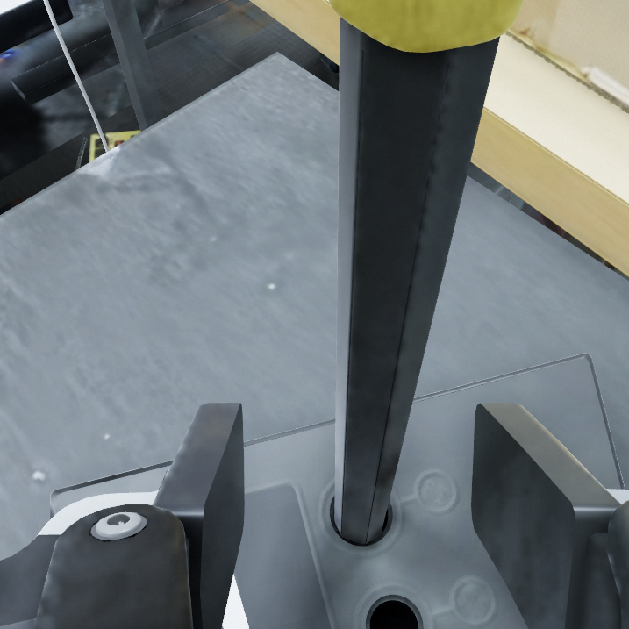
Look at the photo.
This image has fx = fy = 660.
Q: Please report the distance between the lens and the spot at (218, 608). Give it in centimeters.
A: 8.2
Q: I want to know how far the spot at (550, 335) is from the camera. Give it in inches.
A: 8.5
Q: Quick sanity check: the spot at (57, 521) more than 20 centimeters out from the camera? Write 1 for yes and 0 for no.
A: 0
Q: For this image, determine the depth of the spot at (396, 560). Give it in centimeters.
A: 13.8
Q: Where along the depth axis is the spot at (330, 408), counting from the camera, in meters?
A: 0.202
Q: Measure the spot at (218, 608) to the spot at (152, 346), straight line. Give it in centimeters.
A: 14.1
